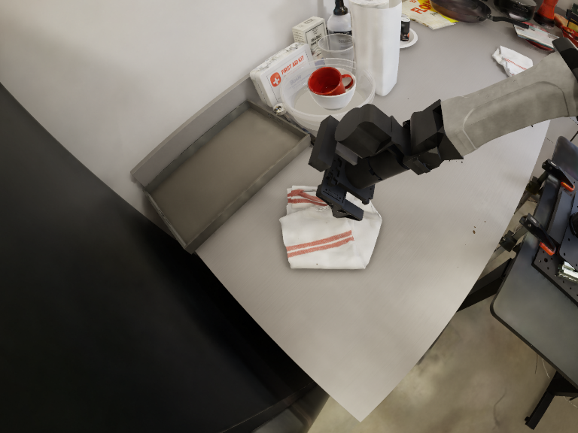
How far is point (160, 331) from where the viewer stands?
335mm

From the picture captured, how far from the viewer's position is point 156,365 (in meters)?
0.259

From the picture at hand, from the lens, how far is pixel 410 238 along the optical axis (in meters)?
0.575

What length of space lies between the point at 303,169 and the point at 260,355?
18.57 inches

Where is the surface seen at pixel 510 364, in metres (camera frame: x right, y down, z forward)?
(1.142, 0.762, 1.055)

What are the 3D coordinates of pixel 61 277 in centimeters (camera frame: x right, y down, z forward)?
(-22.6, 6.0, 22.3)

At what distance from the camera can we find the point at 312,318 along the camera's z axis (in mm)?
544

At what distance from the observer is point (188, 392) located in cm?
26.5

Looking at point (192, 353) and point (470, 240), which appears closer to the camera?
point (192, 353)

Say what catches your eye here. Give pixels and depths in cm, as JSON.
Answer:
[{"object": "red cup", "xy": [323, 85], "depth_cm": 75.4}, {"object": "dark pan", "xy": [481, 9], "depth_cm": 93.5}, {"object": "black cooking pot", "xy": [513, 8], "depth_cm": 85.6}, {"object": "grey tray", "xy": [205, 207], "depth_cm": 71.2}]

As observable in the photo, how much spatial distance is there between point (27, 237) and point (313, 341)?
0.492m

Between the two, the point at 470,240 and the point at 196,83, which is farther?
the point at 196,83

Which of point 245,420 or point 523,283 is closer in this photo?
point 245,420

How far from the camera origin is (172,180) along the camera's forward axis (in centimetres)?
78.0

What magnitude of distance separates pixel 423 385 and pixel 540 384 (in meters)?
0.719

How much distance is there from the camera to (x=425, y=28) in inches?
36.40

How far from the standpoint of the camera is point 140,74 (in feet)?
1.852

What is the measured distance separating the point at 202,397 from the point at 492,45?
4.575 ft
